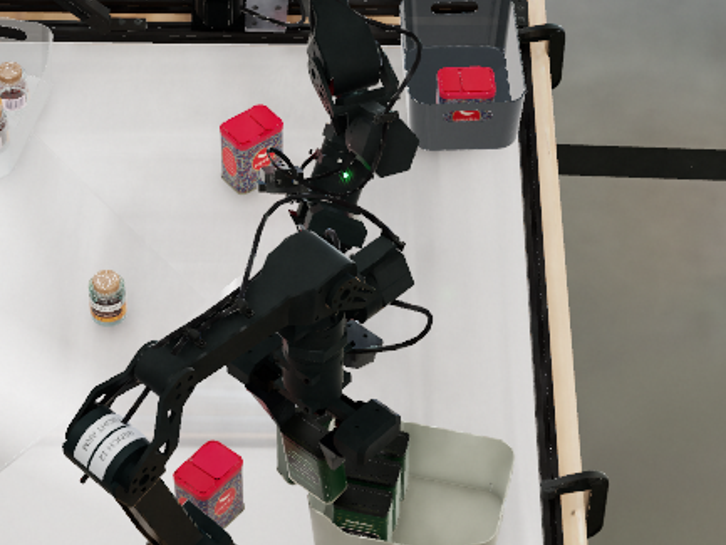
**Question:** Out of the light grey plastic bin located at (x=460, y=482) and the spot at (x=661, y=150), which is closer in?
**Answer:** light grey plastic bin located at (x=460, y=482)

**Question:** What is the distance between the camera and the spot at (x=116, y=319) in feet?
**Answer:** 9.1

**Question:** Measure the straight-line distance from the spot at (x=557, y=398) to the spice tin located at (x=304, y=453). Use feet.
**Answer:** 1.3

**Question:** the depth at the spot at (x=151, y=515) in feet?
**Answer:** 7.5

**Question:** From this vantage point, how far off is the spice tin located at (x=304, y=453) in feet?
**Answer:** 8.1

